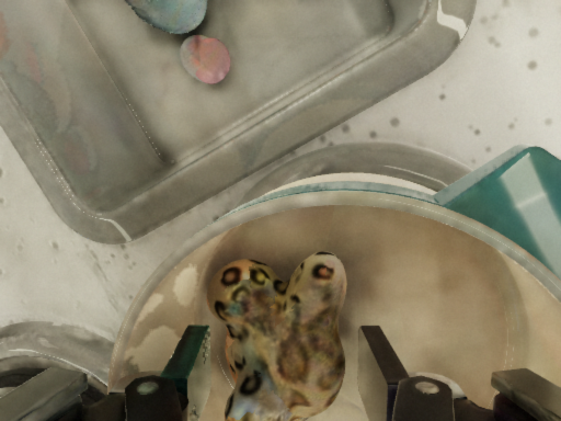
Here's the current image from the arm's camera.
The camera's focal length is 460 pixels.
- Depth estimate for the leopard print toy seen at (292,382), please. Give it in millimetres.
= 145
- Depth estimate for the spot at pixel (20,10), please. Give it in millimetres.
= 216
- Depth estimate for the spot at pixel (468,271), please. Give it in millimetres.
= 153
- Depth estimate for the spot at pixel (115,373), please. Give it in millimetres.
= 119
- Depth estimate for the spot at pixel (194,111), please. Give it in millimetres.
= 249
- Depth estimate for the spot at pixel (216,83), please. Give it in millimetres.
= 243
